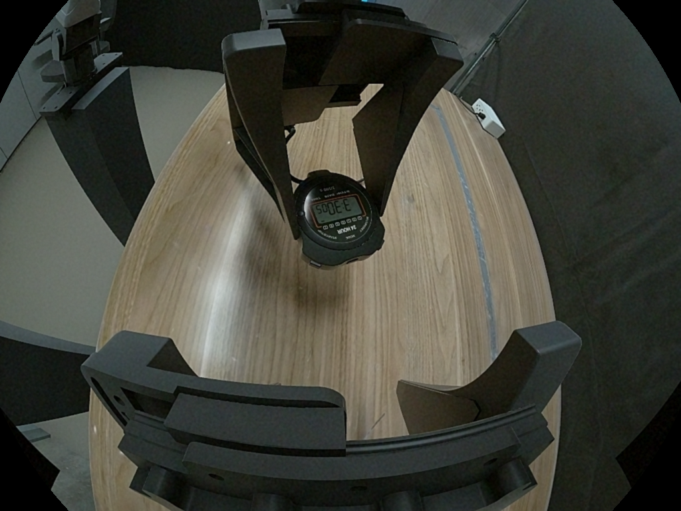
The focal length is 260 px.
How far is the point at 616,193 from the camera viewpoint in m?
0.293

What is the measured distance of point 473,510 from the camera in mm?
24

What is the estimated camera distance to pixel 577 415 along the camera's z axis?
0.286 metres

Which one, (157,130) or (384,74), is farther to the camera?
(157,130)

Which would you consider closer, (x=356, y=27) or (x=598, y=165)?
(x=356, y=27)

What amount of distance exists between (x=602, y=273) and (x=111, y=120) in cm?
100.1

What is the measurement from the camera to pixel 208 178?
0.837ft

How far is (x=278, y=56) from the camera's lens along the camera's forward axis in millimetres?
68

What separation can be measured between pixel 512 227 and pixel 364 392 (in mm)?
460

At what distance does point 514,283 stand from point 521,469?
46.0 cm

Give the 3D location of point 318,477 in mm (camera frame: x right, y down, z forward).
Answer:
(-3, 27, 23)

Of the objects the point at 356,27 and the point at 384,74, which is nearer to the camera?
the point at 356,27

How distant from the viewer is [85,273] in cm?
76.6

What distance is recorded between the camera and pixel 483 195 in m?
0.459

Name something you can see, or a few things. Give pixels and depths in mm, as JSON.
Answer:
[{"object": "white power strip", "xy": [490, 124], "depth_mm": 623}, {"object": "black stopwatch", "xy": [335, 242], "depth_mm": 156}]

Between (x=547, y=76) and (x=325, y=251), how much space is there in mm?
840

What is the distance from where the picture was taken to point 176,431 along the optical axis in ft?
0.092

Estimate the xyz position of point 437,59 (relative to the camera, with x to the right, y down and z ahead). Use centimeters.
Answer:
(4.3, -8.7, 8.6)
